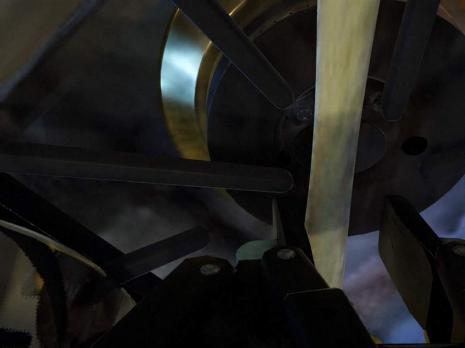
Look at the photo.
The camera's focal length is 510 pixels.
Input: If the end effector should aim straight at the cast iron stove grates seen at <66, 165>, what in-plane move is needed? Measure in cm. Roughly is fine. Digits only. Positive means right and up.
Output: -9, +2
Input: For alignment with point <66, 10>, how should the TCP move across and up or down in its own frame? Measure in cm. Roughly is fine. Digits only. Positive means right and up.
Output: -10, +7
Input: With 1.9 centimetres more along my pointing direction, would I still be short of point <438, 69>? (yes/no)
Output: yes
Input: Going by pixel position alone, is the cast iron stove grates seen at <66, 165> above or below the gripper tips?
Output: above
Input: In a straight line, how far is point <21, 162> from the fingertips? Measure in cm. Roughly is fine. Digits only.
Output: 11
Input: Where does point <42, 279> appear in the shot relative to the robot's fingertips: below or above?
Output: below
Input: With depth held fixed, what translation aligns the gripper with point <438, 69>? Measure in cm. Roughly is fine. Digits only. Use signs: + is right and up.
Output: +4, +5
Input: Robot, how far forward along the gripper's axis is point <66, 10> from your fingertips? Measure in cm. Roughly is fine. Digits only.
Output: 7
